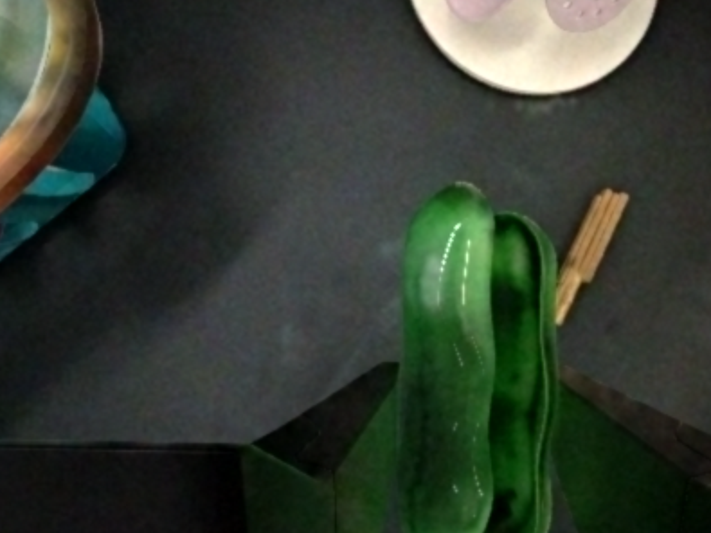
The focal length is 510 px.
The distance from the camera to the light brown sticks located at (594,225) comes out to 9 inches.
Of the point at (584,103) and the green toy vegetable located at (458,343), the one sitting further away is the point at (584,103).
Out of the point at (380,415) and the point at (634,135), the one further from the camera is the point at (634,135).
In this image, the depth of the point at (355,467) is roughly 3 inches.
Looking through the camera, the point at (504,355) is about 4 inches away.
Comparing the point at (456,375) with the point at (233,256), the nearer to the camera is the point at (456,375).
